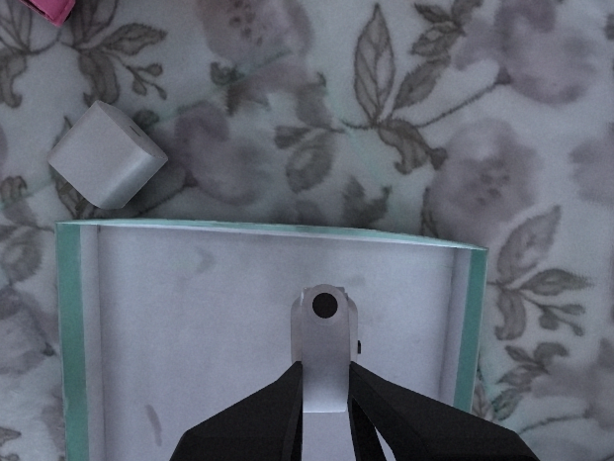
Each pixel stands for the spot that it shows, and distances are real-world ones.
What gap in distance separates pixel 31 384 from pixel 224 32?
271mm

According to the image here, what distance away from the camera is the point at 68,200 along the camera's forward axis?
0.193 meters

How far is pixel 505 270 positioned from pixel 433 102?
116 mm

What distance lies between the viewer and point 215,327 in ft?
0.658

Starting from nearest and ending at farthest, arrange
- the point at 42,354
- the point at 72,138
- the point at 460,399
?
the point at 72,138
the point at 460,399
the point at 42,354

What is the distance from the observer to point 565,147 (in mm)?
182

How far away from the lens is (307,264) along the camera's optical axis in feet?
0.638

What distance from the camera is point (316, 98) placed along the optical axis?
0.182m

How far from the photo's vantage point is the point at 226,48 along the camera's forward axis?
0.588ft

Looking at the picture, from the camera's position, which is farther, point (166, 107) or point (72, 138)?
point (166, 107)

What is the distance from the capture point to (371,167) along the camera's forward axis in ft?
0.612

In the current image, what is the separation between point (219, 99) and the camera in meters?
0.183

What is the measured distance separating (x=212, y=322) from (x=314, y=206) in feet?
0.339

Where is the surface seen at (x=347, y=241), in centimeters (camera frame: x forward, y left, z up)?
(19.2, -2.6, -0.7)

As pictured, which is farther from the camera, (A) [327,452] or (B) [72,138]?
(A) [327,452]

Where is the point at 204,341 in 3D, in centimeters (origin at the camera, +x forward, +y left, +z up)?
(20.2, 6.9, -7.5)

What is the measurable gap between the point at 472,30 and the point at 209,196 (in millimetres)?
185

